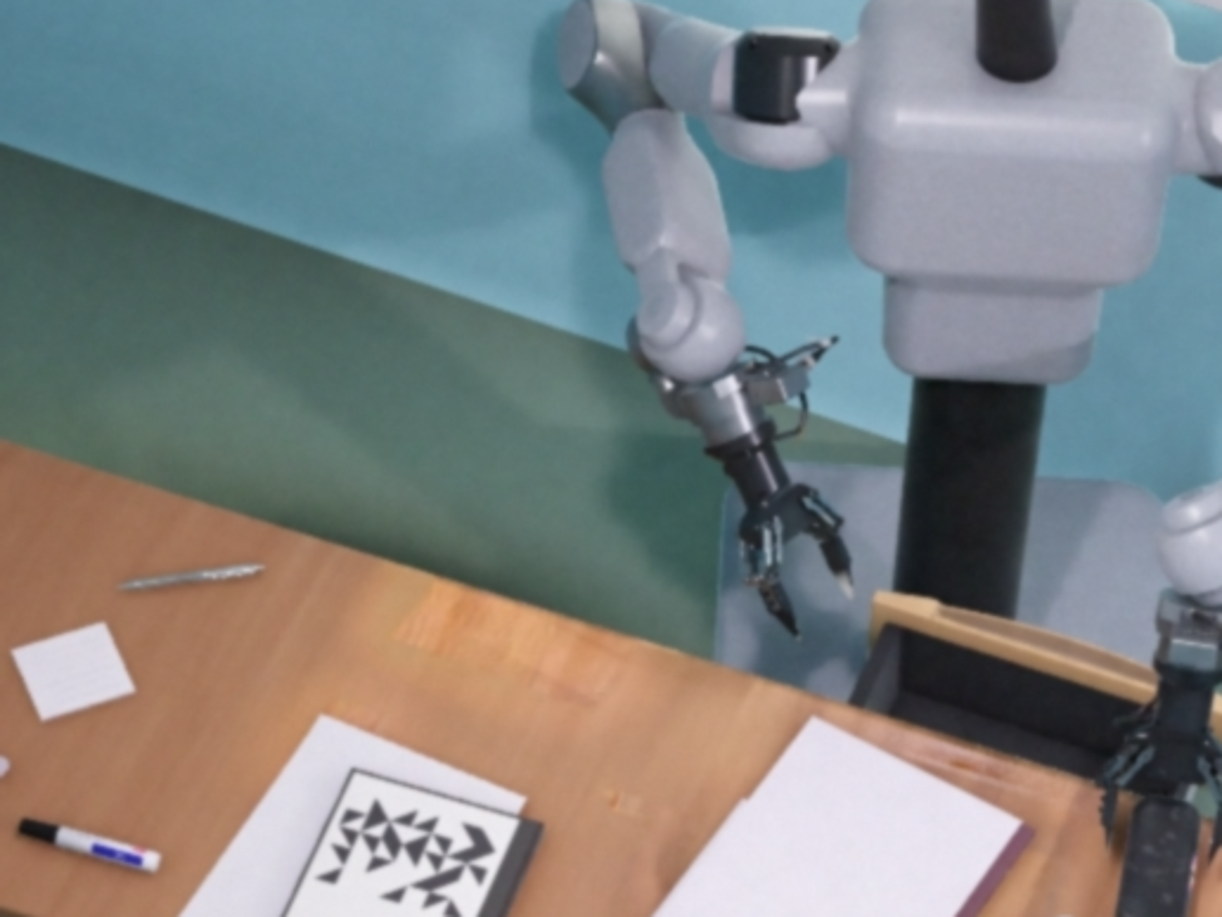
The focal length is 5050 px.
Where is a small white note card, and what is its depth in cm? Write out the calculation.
Position in the image: (79, 657)
Opposite edges: (26, 686), (120, 656)
Size in the image = √((120 - 26)² + (686 - 656)²) = 99 px
Physical size ≈ 8.9 cm
Distance = focal length · physical size / size in the image = 5050 · 8.9 / 99 = 454.0 cm
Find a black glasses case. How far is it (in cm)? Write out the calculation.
Position in the image: (1166, 847)
Opposite edges: (1123, 866), (1193, 878)
Size in the image = √((1193 - 1123)² + (878 - 866)²) = 71 px
Physical size ≈ 6.3 cm
Distance = focal length · physical size / size in the image = 5050 · 6.3 / 71 = 448.1 cm
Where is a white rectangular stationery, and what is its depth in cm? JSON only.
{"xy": [804, 896], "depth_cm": 445.9}
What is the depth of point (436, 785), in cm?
451.5
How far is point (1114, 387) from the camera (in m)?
5.551
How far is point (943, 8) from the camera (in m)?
4.531
